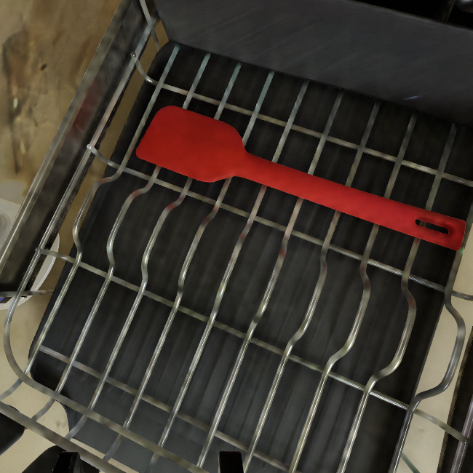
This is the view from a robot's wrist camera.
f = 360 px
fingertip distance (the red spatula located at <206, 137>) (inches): 10
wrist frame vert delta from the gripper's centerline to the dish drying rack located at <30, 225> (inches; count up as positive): 1
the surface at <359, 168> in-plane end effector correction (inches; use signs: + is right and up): [6, 2]
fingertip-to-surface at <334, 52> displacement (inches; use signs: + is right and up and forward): [4, 6, 8]
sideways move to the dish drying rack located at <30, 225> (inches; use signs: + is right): -4
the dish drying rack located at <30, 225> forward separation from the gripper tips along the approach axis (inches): 7
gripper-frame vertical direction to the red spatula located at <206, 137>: up
